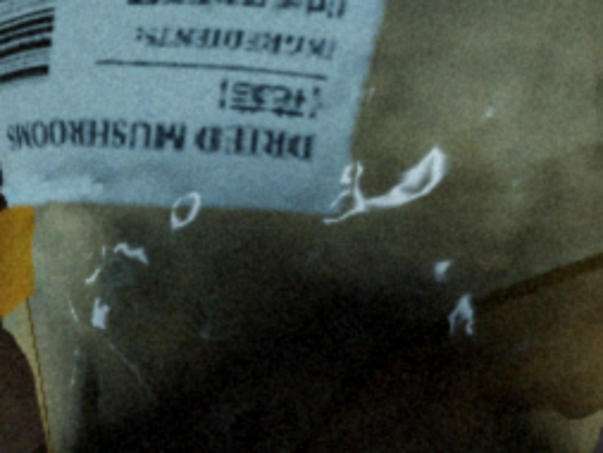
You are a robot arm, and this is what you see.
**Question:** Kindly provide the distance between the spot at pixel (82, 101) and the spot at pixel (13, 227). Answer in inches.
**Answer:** ~0.6 in.

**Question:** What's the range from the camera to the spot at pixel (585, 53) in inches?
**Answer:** ~2.8 in.

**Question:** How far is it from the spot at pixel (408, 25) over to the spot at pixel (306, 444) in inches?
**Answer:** ~1.7 in.

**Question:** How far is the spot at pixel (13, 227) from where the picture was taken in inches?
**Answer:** ~3.0 in.

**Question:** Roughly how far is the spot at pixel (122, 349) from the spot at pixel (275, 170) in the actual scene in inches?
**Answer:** ~0.8 in.

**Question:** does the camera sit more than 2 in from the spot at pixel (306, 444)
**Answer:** Yes.

